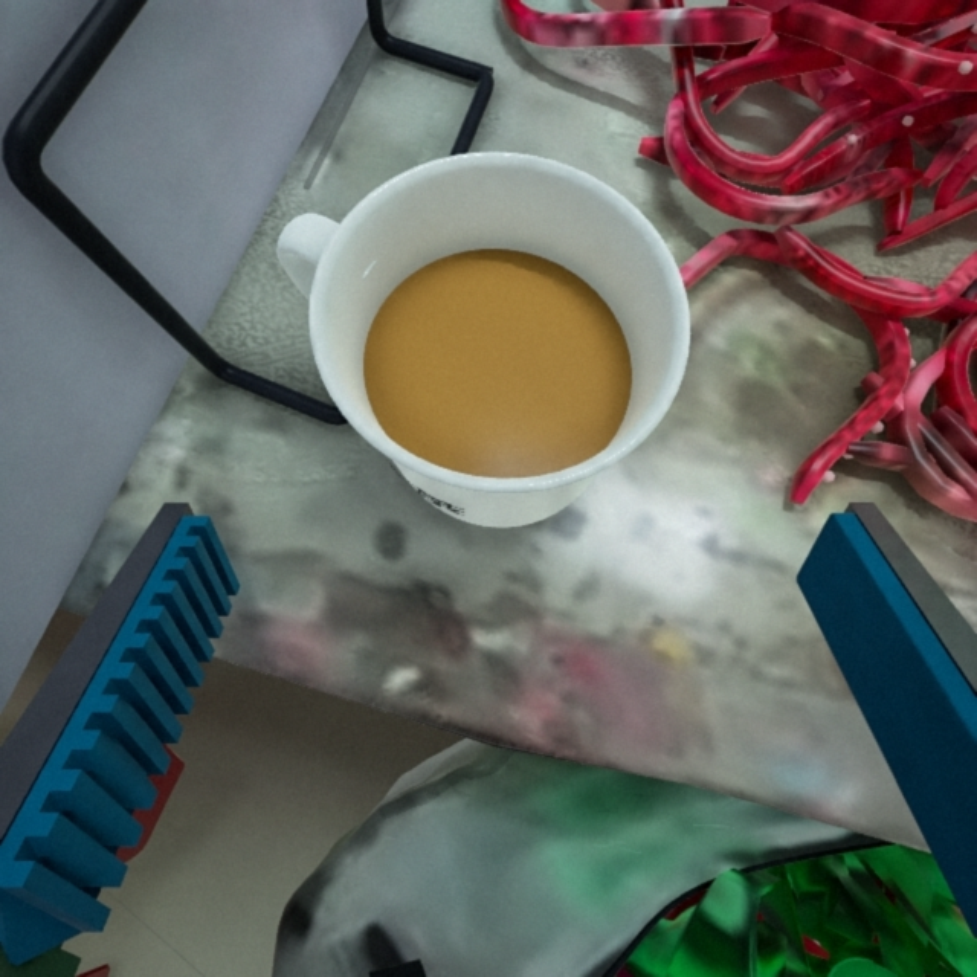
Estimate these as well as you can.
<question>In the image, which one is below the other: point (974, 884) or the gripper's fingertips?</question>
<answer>Point (974, 884)</answer>
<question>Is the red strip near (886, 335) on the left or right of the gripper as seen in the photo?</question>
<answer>Right</answer>
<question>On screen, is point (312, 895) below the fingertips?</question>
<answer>Yes</answer>
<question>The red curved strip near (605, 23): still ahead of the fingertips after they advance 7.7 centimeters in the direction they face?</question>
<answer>Yes</answer>
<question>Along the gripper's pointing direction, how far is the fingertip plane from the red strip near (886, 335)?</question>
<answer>Approximately 11 centimeters</answer>
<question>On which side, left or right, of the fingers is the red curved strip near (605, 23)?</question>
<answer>Right</answer>
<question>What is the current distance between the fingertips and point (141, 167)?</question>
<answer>Approximately 14 centimeters</answer>
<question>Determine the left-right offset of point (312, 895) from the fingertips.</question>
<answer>Left 9 centimeters</answer>
